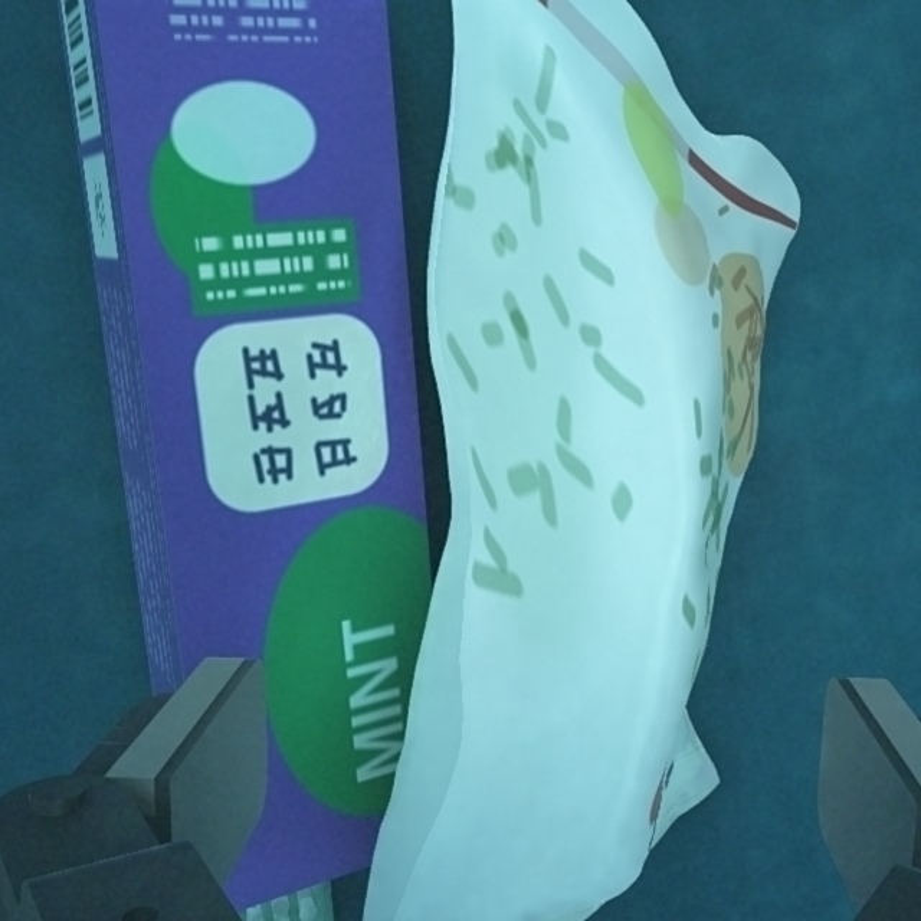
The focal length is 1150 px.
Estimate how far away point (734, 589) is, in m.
0.301
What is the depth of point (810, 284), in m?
0.289
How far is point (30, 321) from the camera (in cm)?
23.8
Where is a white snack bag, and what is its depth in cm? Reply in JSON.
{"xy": [609, 407], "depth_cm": 18.7}
